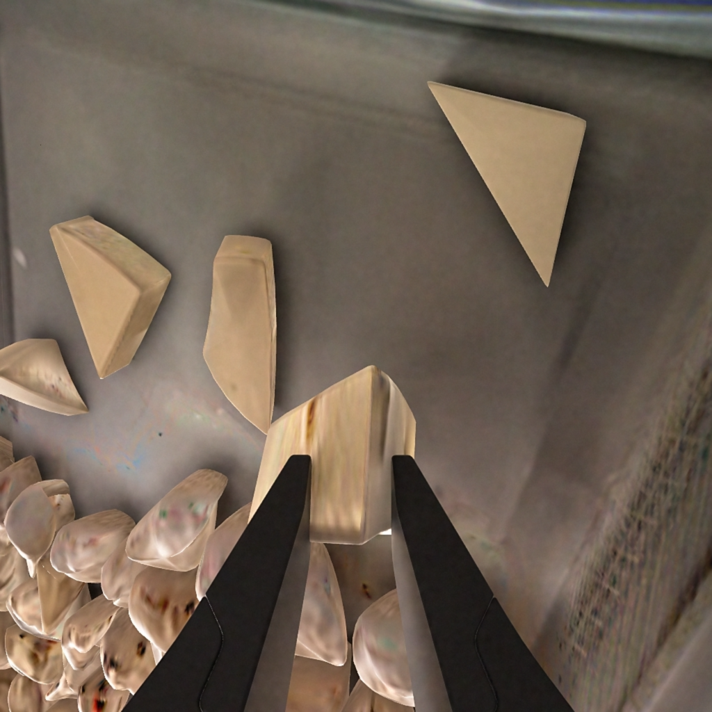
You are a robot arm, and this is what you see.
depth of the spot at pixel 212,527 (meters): 0.213
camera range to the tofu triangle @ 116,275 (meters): 0.189
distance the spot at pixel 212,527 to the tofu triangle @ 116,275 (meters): 0.105
